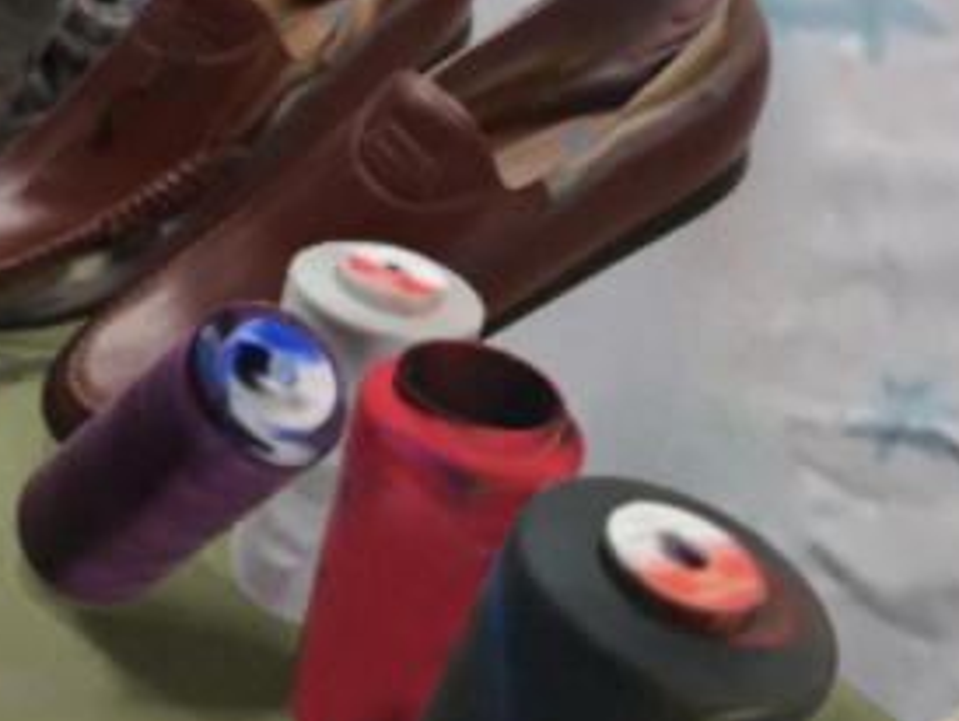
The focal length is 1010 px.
To pick up the purple thread cone at (271, 407), how wide is it across? I need it in cm. Answer: 4.2 cm
What's the camera's distance to the purple thread cone at (271, 407)? I need it in cm. Answer: 21.7 cm
